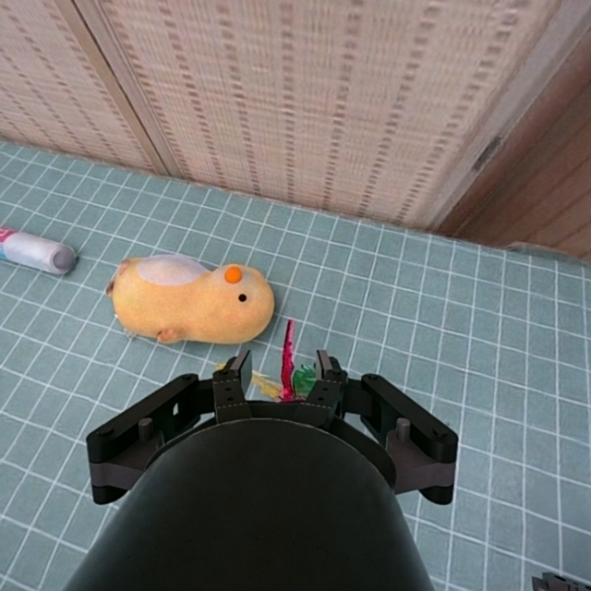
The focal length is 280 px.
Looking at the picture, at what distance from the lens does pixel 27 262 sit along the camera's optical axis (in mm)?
404

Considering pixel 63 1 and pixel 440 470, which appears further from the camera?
pixel 63 1

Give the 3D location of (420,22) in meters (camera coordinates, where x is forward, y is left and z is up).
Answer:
(0.243, -0.110, 0.239)

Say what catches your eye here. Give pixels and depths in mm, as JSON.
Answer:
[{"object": "yellow plush toy", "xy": [232, 304], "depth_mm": 325}]

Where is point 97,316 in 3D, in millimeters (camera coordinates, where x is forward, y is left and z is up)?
(410, 293, -31)

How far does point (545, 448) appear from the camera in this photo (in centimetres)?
34.9

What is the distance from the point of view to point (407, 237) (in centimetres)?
45.6

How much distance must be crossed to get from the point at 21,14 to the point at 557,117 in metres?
0.600

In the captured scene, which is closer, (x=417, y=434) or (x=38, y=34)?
(x=417, y=434)

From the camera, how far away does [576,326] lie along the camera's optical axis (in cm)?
40.3

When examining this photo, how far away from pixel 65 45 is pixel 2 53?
115 mm

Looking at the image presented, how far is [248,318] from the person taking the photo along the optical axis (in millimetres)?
332

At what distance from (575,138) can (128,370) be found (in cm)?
60.1

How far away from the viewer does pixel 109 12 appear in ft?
0.967

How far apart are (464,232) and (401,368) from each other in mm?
260

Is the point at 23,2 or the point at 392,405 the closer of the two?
the point at 392,405

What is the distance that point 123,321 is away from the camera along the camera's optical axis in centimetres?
33.8

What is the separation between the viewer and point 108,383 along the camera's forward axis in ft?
1.236
